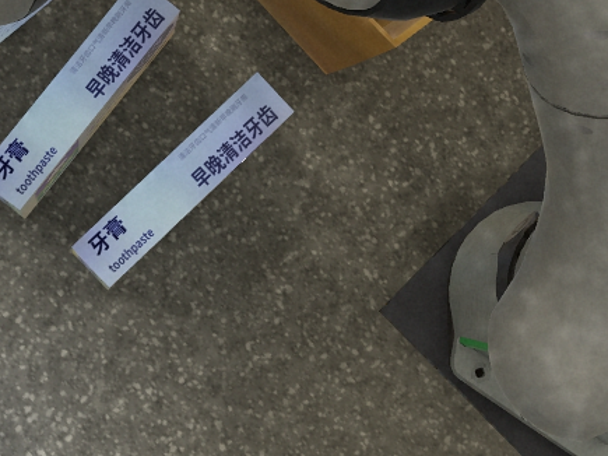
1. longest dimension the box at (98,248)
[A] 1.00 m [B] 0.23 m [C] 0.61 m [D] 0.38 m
B
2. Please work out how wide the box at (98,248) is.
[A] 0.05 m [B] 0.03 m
A
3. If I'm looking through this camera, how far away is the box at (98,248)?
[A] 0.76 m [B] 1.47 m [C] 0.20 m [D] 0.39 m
B
